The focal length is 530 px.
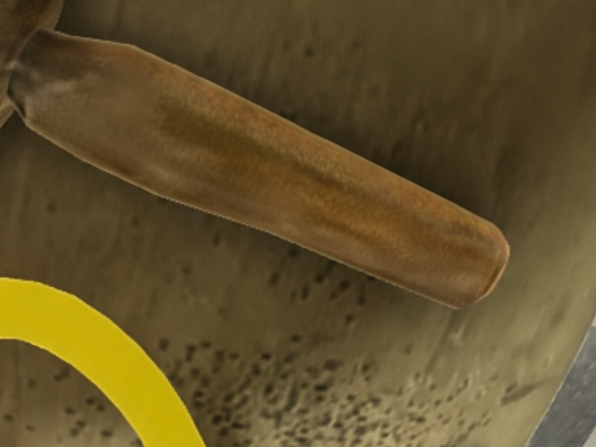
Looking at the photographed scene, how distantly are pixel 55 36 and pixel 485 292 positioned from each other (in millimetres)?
121

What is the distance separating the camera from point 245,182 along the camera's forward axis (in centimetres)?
10.9

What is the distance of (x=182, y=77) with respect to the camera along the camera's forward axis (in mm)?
104

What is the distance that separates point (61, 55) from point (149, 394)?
2.66 inches

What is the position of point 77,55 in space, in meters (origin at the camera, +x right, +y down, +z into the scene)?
(-0.043, -0.033, 0.096)

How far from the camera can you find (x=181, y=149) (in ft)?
0.339

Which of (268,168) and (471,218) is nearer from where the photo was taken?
(268,168)

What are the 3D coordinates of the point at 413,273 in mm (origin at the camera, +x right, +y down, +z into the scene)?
(28, 12, 127)

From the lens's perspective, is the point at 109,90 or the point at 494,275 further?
the point at 494,275

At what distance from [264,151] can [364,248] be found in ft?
0.107

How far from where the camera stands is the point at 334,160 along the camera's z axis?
0.380 feet

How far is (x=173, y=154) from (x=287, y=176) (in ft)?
0.080

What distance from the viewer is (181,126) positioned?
0.102 m

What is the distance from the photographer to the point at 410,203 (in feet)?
0.401

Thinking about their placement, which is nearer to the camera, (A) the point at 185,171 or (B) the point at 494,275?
(A) the point at 185,171

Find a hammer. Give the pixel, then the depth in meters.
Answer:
[104,88], 0.097 meters

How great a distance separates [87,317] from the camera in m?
0.069

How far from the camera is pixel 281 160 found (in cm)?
11.0

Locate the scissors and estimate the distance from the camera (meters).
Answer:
(157, 417), 0.073 meters
